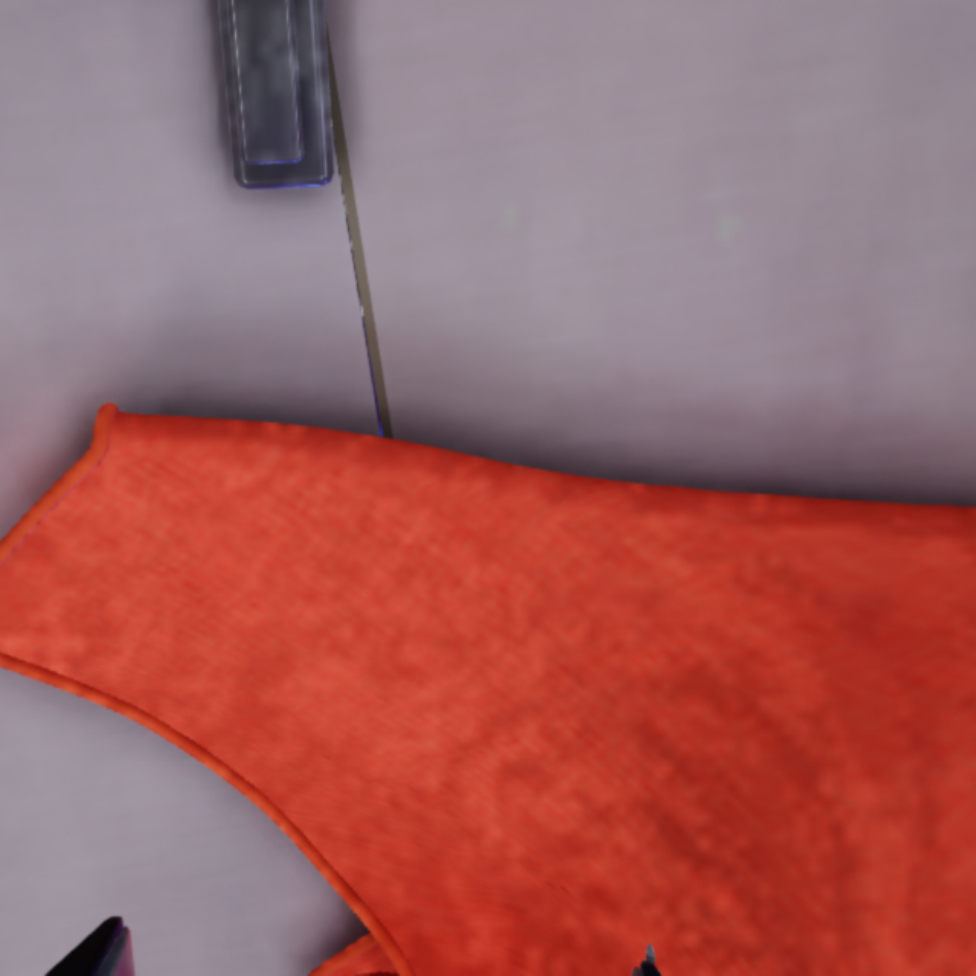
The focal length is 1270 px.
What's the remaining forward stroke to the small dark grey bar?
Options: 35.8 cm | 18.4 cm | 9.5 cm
9.5 cm
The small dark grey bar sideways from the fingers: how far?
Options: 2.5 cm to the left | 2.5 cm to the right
2.5 cm to the left
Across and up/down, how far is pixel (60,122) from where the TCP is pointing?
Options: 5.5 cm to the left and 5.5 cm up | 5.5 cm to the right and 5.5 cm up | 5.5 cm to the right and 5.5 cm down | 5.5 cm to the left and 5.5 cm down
5.5 cm to the left and 5.5 cm up
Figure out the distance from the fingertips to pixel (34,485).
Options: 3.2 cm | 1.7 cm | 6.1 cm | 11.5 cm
11.5 cm
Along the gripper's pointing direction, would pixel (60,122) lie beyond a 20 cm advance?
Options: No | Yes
No
